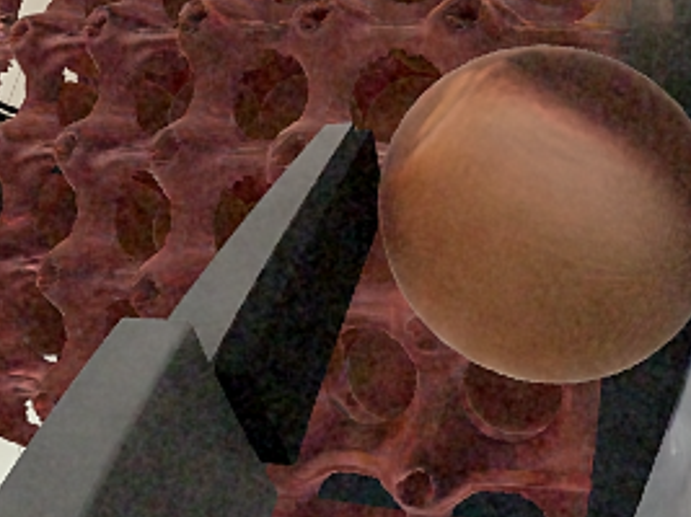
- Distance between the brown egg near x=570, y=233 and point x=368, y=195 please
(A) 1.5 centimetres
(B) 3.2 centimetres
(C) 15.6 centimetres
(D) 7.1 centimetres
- (B) 3.2 centimetres
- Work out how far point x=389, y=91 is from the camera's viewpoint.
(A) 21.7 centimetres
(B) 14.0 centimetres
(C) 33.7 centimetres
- (A) 21.7 centimetres
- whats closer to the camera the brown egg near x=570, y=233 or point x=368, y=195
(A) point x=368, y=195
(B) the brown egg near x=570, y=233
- (B) the brown egg near x=570, y=233
